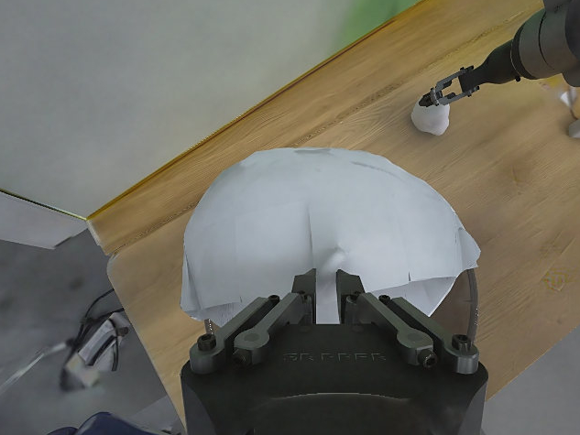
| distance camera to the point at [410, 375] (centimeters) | 8 |
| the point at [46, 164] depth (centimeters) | 47 |
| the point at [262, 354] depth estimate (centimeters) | 9 |
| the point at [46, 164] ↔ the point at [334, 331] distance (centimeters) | 54 |
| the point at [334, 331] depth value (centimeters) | 10 |
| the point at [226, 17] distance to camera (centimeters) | 46 |
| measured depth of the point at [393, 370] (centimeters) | 8 |
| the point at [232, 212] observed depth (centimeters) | 25 |
